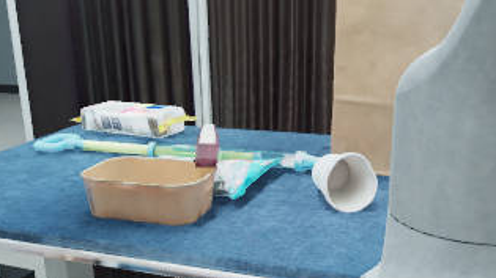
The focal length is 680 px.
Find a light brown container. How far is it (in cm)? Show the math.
Pixel: (133, 175)
Edges: (85, 185), (212, 194)
Apparent span = √((212 - 85)² + (194 - 185)²) = 127 px
Real span ≈ 16.2 cm
Distance = focal length · real span / apparent span = 680 · 16.2 / 127 = 86.7 cm
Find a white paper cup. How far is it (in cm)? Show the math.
Pixel: (340, 184)
Edges: (329, 154), (365, 206)
Apparent span = √((365 - 329)² + (206 - 154)²) = 63 px
Real span ≈ 8.8 cm
Distance = focal length · real span / apparent span = 680 · 8.8 / 63 = 95.0 cm
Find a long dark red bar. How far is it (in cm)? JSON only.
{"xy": [208, 151], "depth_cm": 90.6}
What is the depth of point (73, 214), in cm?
88.7
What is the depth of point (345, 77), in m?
1.001
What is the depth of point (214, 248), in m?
0.765
